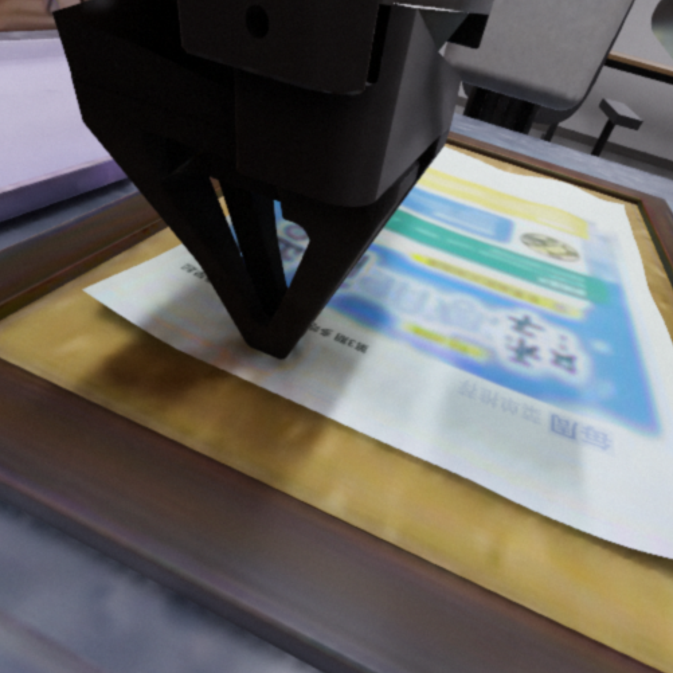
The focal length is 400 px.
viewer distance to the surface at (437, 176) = 0.29 m
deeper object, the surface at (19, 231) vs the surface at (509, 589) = The surface at (19, 231)
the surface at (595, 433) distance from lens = 0.13 m
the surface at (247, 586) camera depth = 0.08 m
